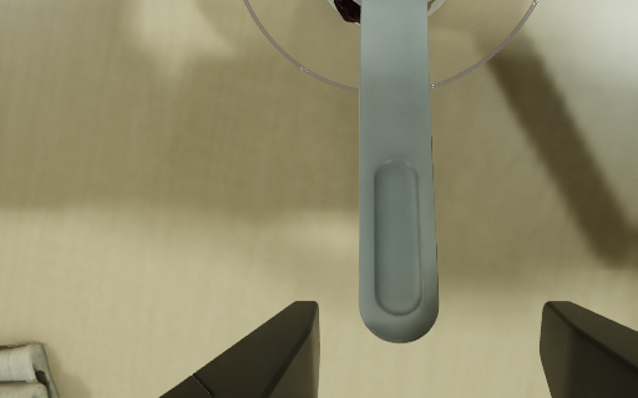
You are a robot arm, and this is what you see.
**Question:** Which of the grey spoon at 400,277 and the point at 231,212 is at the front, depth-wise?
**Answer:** the grey spoon at 400,277

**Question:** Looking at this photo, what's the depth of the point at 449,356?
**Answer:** 0.277 m

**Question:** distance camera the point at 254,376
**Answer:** 0.075 m

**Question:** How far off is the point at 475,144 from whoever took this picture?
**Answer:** 0.251 m

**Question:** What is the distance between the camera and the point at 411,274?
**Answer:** 0.152 m

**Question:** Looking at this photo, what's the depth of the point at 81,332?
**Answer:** 0.291 m

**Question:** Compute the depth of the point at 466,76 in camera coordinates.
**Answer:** 0.244 m

